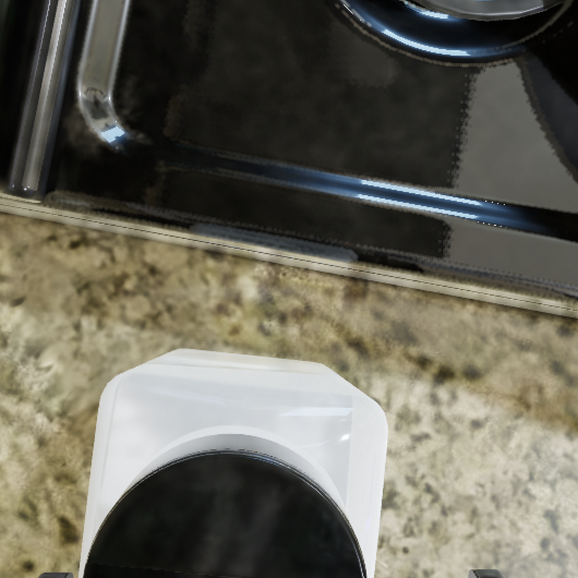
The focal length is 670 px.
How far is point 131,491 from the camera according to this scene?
0.125m

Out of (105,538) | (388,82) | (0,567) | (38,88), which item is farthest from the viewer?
(0,567)

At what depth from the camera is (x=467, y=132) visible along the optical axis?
253 millimetres

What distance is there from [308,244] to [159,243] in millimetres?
85

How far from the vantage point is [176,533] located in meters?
0.125

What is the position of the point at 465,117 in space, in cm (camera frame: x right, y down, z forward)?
(6.7, -6.5, 25.4)

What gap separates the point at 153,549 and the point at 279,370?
4.16 inches

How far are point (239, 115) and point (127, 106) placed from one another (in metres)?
0.042

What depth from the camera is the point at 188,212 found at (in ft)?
0.783

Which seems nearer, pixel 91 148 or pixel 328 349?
pixel 91 148

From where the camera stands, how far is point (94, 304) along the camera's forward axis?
0.963 ft

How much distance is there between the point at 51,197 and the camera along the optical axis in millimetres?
238

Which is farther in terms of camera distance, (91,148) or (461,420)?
(461,420)

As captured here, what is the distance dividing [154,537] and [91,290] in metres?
0.186

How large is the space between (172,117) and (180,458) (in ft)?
0.515

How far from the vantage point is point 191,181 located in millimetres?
239

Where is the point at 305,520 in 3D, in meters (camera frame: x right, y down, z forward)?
(0.003, 0.044, 0.126)

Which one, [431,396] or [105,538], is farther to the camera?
[431,396]

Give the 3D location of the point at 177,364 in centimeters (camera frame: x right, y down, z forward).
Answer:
(-3.4, 2.3, 20.4)

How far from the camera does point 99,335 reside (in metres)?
0.293

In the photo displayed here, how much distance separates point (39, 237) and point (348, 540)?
219 mm

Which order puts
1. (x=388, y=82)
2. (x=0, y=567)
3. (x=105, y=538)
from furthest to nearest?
(x=0, y=567) > (x=388, y=82) > (x=105, y=538)

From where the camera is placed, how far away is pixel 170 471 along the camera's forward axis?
12.5cm
